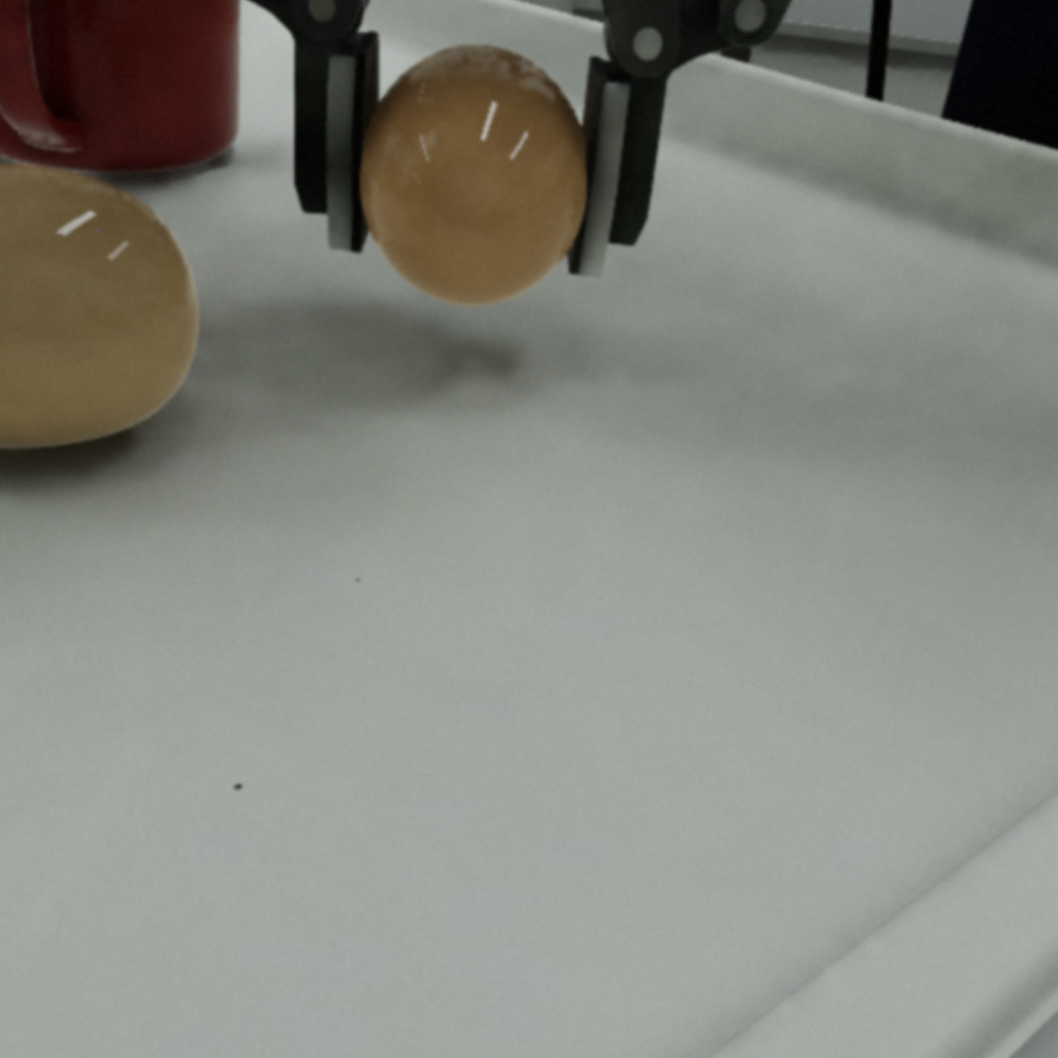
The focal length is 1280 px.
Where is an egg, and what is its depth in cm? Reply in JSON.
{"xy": [445, 128], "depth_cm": 22.3}
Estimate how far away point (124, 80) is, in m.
0.335
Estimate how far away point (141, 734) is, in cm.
15.8
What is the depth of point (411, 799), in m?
0.153
